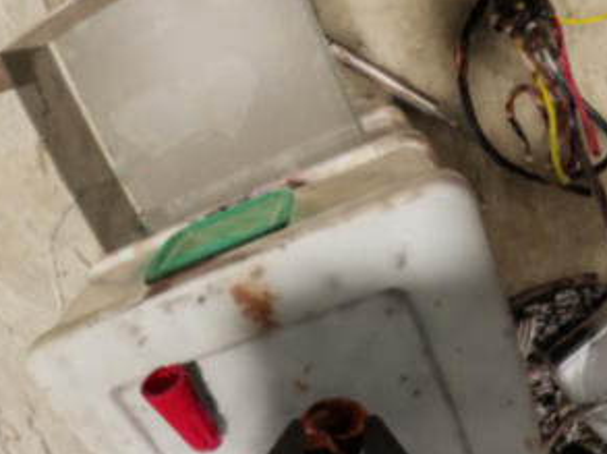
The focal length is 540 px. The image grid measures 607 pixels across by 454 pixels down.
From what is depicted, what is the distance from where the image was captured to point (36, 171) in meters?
0.28

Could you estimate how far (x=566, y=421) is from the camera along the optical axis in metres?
0.27

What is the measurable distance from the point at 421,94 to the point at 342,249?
147 mm

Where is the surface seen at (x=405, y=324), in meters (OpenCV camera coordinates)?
(0.024, 0.023, 0.127)

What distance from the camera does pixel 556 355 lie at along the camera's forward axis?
27.3cm

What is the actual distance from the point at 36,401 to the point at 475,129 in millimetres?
330

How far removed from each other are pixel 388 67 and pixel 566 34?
9.4 centimetres

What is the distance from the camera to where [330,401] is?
107 millimetres

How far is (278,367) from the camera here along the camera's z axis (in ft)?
0.44

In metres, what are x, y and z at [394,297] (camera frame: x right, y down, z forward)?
(0.021, 0.016, 0.124)

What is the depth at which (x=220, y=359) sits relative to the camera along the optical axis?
0.435ft

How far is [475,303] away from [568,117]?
149 millimetres

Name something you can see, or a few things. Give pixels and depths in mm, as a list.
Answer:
- red wire nut (177, 407): 125 mm

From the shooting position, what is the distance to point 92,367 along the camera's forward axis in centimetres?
13.4

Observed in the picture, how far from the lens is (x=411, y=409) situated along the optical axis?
0.450 ft
